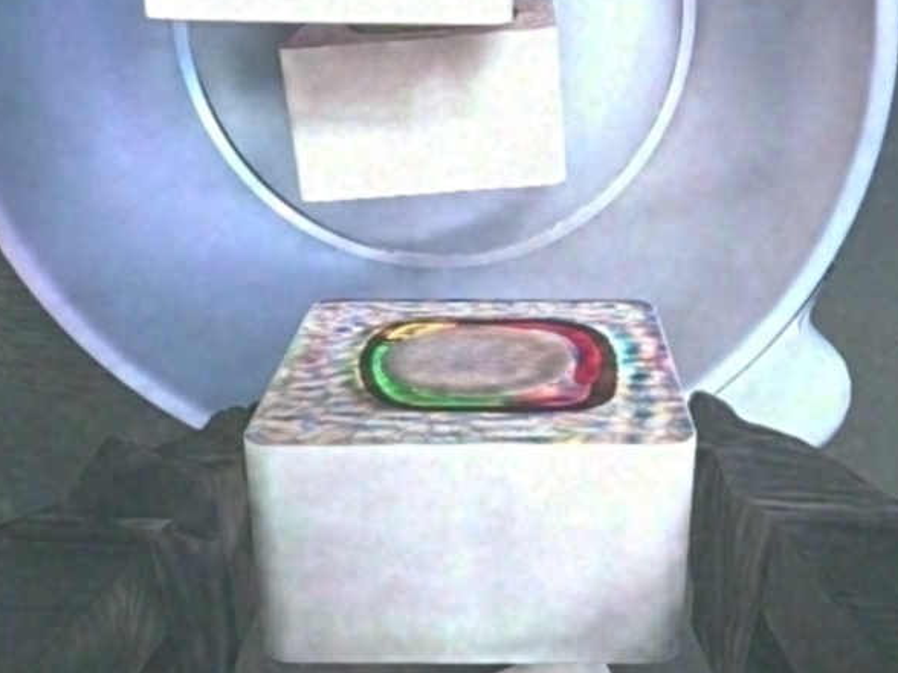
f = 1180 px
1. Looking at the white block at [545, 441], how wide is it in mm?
37 millimetres
